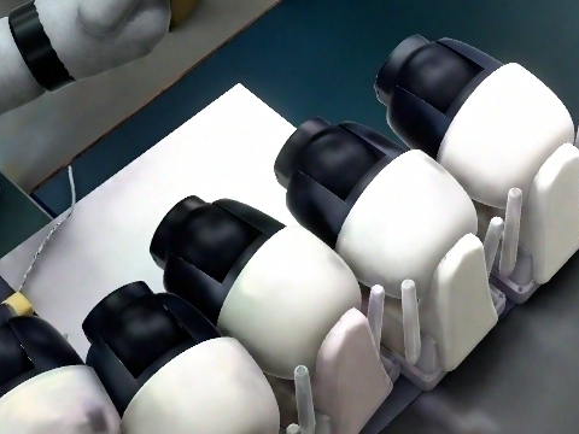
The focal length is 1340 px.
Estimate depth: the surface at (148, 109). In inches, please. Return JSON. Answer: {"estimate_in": 52}
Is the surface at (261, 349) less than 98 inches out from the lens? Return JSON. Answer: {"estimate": true}
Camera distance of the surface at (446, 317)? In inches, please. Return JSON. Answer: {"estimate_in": 42}
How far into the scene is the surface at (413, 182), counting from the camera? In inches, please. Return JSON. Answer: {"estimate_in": 41}
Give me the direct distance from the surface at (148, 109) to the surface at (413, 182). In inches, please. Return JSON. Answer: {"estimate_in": 15}
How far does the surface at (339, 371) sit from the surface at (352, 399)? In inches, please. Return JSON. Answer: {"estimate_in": 2}
